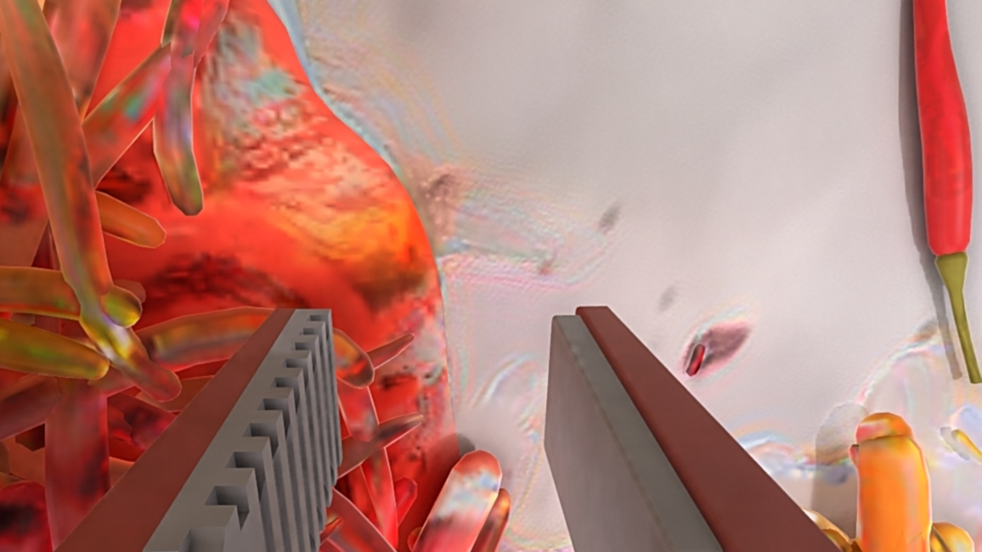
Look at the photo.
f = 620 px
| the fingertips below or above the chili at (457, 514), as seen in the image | above |
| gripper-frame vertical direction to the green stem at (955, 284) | down |
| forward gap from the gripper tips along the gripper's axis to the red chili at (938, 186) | 3.1 inches |
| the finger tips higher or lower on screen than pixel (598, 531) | higher |
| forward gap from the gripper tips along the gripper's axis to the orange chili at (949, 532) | 1.9 inches |
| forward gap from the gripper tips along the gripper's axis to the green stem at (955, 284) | 2.9 inches |
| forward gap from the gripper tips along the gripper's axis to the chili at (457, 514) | 1.7 inches |
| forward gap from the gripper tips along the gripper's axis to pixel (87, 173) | 1.2 inches |
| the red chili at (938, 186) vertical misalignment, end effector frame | up: 0.5 inches |
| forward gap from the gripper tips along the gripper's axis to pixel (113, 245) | 2.0 inches |
